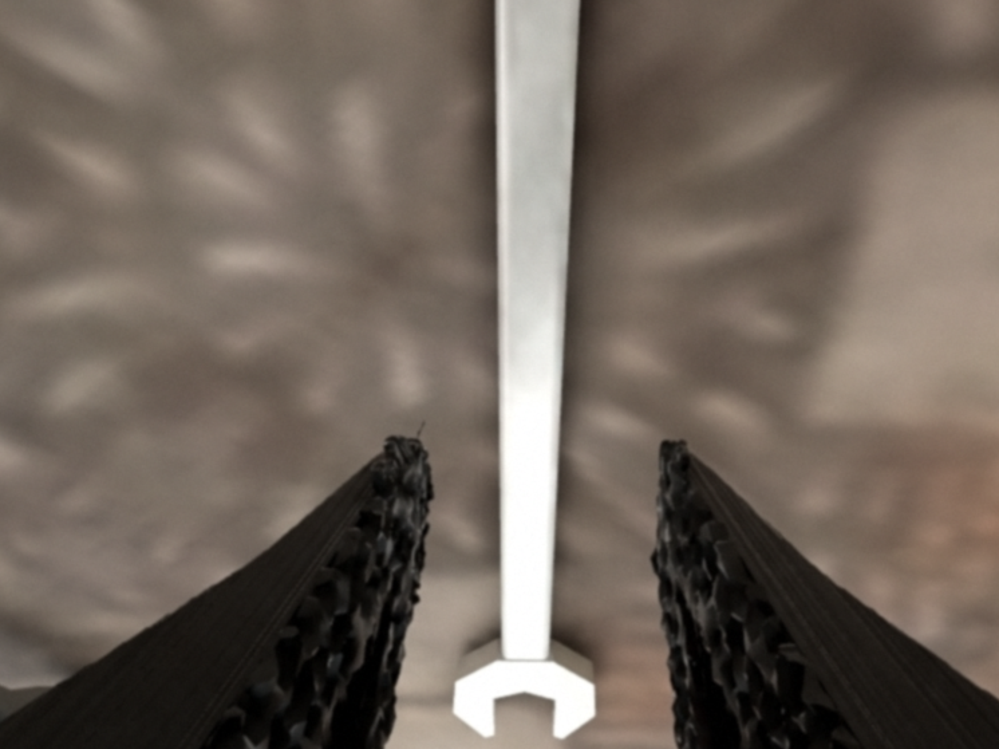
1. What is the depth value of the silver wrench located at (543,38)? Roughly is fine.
Its depth is about 8 centimeters.
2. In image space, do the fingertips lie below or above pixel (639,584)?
In the picture, the fingertips are above pixel (639,584).
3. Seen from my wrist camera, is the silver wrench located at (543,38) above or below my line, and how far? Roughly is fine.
Looks like 6 centimeters up.
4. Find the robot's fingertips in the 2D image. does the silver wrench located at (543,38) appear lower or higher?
In the 2D image, the silver wrench located at (543,38) appears higher than the robot's fingertips.
